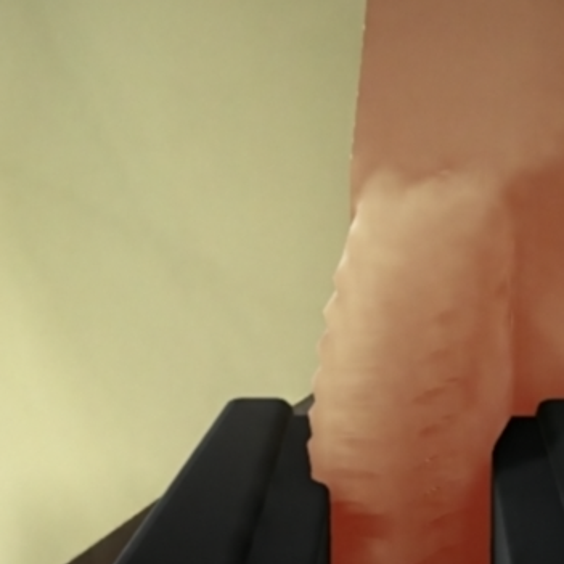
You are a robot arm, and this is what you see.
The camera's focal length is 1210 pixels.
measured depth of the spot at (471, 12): 71 millimetres
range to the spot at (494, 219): 66 millimetres
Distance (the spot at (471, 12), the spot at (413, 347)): 23 millimetres
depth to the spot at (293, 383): 180 millimetres
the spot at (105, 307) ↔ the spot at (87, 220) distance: 15 millimetres
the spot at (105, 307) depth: 204 millimetres
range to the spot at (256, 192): 178 millimetres
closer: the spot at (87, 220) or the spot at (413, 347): the spot at (413, 347)
